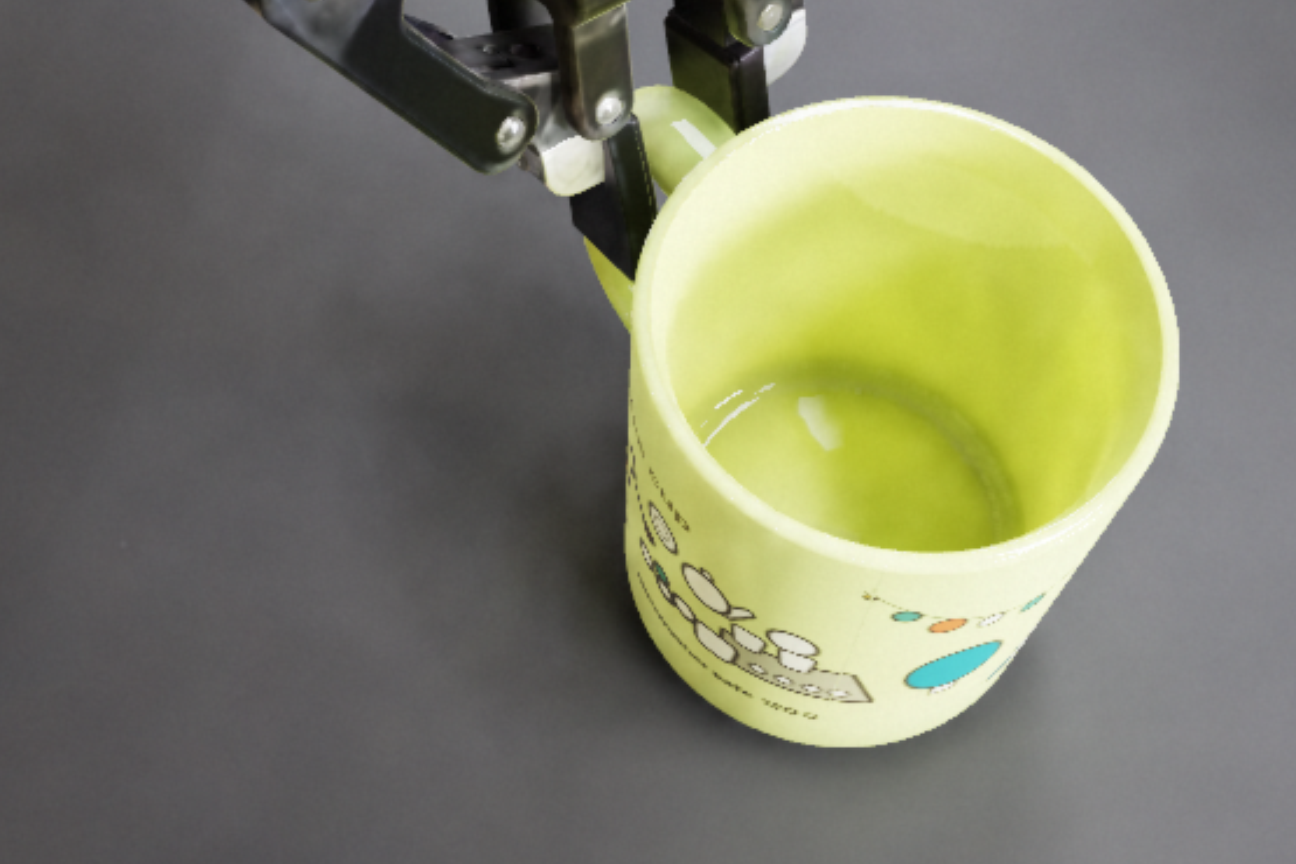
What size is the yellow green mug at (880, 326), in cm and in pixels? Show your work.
Physical size ~ 12.0 cm
Edge pixels: (862, 747), (890, 96)
Size in pixels = sqrt((890 - 862)**2 + (747 - 96)**2) = 652 px
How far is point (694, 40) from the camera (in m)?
0.31
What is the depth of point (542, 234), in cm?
41.4
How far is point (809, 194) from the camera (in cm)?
31.4
